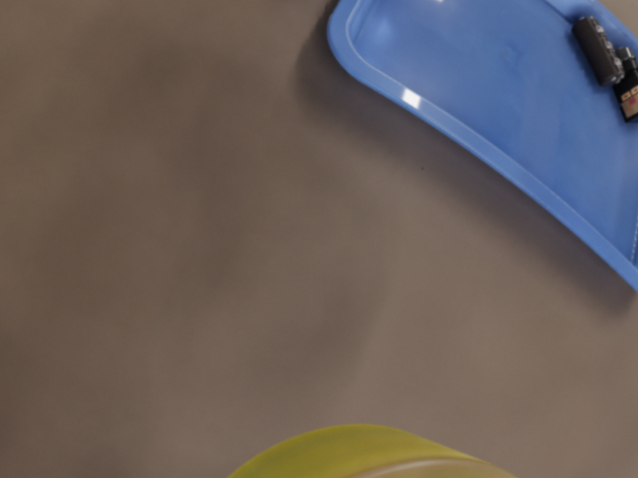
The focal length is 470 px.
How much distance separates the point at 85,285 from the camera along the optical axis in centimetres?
24.6

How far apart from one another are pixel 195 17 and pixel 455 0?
8.45 inches

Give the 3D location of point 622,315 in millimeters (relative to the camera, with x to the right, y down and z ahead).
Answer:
(264, 55, 350)

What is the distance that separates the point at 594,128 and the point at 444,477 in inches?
15.15

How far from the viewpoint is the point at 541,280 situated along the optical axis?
0.329 metres

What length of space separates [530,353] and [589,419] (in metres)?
0.090

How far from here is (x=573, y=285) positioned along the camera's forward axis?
338mm

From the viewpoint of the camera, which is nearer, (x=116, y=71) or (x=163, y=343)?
(x=163, y=343)

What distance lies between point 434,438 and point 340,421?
6.8 centimetres

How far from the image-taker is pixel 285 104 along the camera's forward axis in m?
0.299

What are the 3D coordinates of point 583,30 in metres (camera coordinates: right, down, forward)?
(0.258, -0.193, 0.376)

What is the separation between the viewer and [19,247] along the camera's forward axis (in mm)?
239

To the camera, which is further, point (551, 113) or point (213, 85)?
point (551, 113)

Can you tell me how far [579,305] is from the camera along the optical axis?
1.105 ft

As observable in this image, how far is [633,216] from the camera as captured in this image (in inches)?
14.49

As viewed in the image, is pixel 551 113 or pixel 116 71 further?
pixel 551 113

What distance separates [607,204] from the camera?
359 mm
